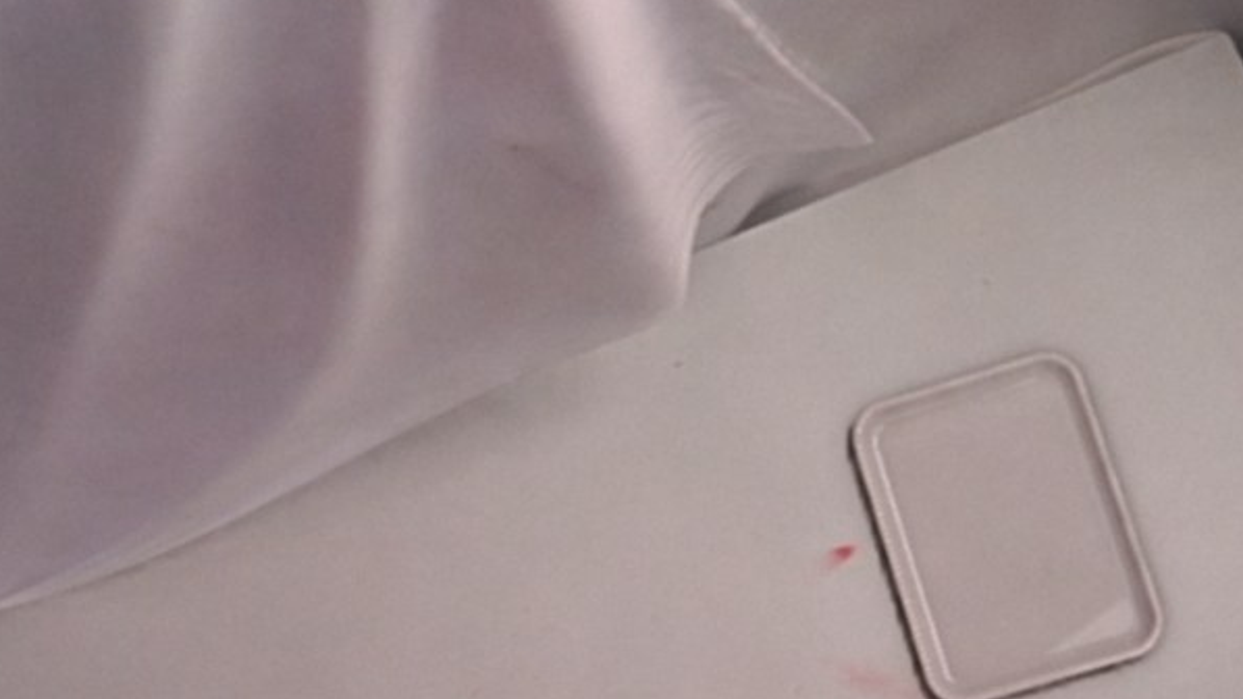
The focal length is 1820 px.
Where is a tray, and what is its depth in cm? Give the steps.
Location: (994, 581)
Endpoints: (960, 377), (1054, 679)
Size in the image = √((1054 - 960)² + (679 - 377)²) = 316 px
Actual size ≈ 25.9 cm
Depth = focal length · actual size / size in the image = 1820 · 25.9 / 316 = 149.2 cm
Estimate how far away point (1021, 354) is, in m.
1.51
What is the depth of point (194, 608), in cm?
157.9
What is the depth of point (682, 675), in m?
1.50
